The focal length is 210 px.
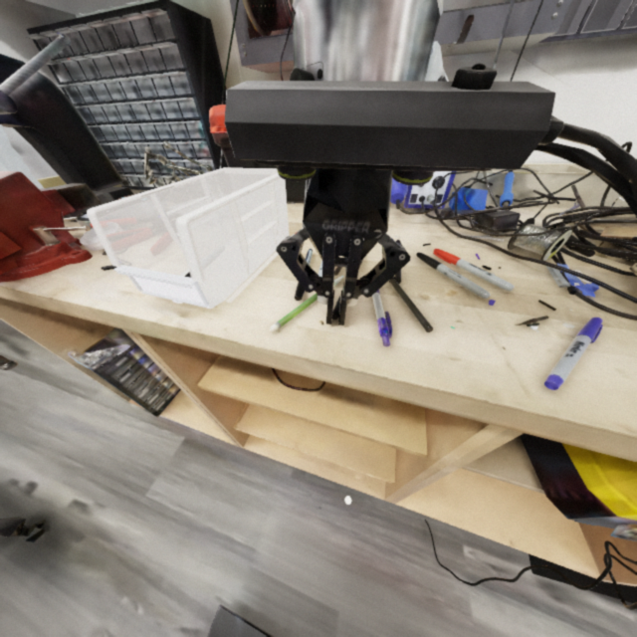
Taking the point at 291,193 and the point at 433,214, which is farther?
the point at 291,193

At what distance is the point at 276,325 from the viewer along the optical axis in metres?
0.255

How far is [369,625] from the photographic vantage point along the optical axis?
2.107 ft

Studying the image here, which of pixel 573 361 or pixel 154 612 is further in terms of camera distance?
pixel 154 612

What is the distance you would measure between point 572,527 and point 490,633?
409mm

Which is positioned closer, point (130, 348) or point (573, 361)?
point (573, 361)

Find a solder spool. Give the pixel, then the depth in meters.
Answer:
(537, 246), 0.343 meters

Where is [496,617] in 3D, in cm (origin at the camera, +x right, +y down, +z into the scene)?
(54.1, 91.0, 64.5)

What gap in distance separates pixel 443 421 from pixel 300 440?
0.498m

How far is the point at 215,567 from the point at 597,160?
124.0cm

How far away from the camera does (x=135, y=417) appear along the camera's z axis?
1122mm

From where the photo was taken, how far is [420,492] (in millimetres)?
757

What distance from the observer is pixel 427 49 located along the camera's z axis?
0.396 ft

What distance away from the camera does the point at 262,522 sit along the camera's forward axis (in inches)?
32.09

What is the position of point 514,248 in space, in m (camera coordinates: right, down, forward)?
(0.360, -0.129, 0.390)

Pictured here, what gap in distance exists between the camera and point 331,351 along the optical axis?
23.5 cm

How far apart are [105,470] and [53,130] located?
4.140ft

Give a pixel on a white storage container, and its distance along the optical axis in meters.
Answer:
[219,234], 0.266 meters

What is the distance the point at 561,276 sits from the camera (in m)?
0.314

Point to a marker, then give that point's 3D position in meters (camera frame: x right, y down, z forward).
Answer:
(553, 382), at (0.210, 0.057, 0.189)
